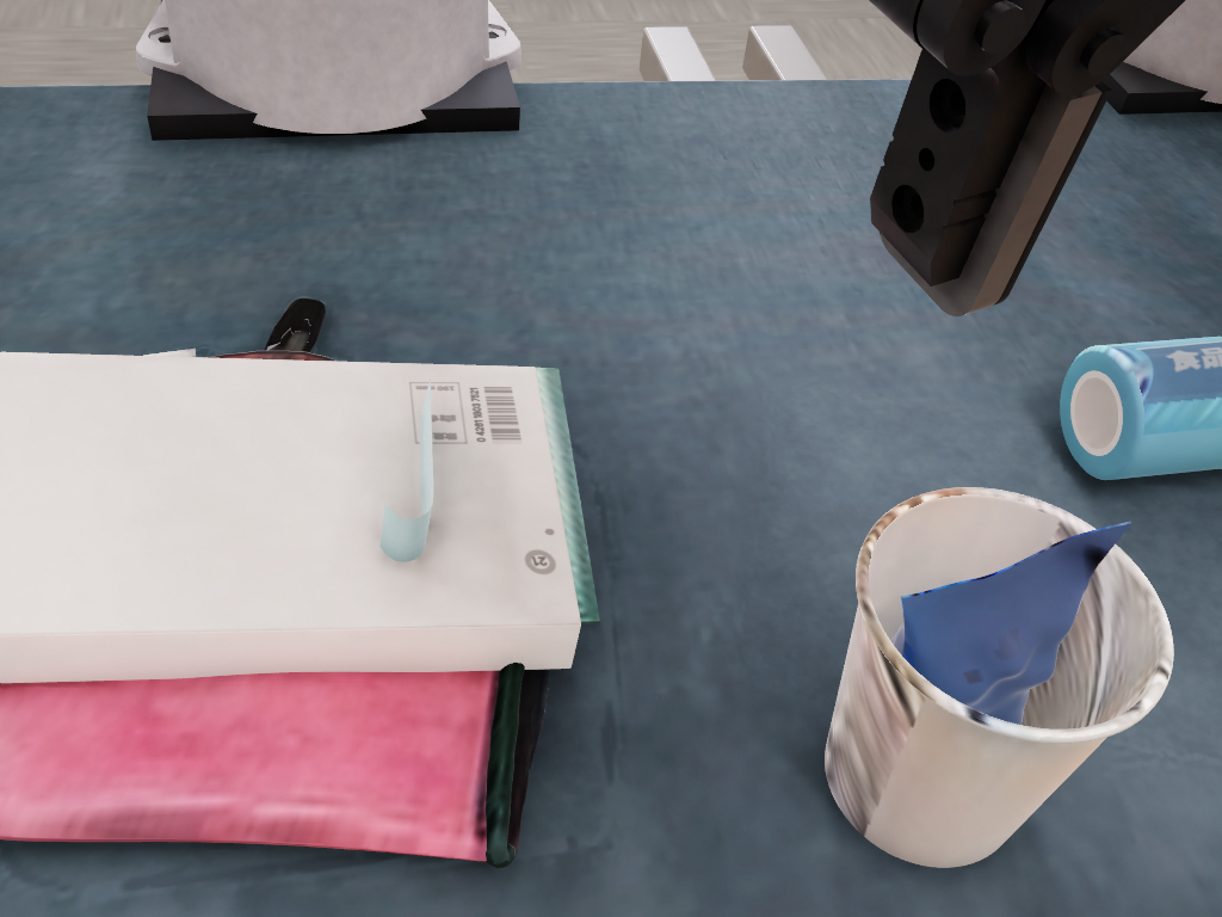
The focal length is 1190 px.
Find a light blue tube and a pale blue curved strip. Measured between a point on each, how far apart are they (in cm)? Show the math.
Light blue tube: at (1140, 432), depth ≈ 41.2 cm
Pale blue curved strip: at (393, 548), depth ≈ 34.1 cm
Offset in the image plane ≈ 24.7 cm
Depth offset = 41.2 − 34.1 = 7.1 cm
Distance = √(offset in the image plane² + depth offset²) = √(24.7² + 7.1²) = 25.7 cm
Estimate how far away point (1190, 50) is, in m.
0.647
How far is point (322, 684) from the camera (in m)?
0.334
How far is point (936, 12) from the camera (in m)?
0.118
